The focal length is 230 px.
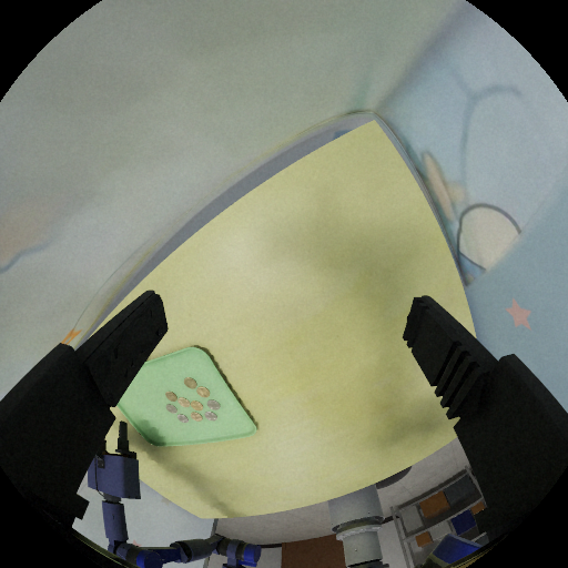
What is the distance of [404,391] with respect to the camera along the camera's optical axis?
34.2 cm

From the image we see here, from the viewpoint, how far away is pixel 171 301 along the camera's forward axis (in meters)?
0.31

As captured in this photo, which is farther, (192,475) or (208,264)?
(192,475)

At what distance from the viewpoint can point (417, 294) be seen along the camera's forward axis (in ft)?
0.99

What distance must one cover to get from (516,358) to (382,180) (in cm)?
29.7

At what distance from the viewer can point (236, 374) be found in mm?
337

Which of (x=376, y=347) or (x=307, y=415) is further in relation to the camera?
(x=307, y=415)

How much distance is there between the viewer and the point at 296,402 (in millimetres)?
347

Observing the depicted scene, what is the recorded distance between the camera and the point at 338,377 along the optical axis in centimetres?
33.5

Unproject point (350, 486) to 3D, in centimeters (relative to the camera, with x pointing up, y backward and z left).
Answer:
(-51.7, -41.7, -16.9)

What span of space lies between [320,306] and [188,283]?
186mm

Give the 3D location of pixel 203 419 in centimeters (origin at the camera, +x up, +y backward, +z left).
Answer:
(-25.1, -36.1, 14.9)

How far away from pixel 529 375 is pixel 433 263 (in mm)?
321

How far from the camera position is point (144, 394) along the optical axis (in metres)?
0.35

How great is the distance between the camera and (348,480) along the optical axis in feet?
1.34

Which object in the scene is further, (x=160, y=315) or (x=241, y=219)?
(x=241, y=219)

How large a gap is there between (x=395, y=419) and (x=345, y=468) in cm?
17.6

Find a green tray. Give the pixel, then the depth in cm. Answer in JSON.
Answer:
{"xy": [183, 363], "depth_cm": 33.3}
